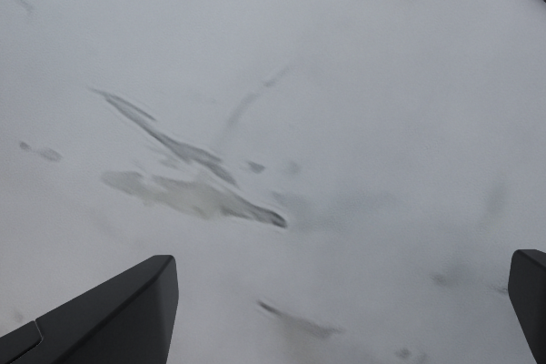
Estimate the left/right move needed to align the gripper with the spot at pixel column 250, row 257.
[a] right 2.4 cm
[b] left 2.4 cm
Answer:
b
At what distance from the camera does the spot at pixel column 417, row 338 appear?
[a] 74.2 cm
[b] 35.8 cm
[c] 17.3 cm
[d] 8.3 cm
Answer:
c
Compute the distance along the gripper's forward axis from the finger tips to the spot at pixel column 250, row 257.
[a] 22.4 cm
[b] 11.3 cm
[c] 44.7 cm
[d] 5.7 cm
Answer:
d
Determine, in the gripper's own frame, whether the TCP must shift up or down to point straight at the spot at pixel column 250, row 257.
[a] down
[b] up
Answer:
a
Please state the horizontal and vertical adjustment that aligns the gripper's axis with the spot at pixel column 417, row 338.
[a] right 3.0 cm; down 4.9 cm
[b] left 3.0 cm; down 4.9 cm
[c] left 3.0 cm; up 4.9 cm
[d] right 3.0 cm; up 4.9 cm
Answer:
a
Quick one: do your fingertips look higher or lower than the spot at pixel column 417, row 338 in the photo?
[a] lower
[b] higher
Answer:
b
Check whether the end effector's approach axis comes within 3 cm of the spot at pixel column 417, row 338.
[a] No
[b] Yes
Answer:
a
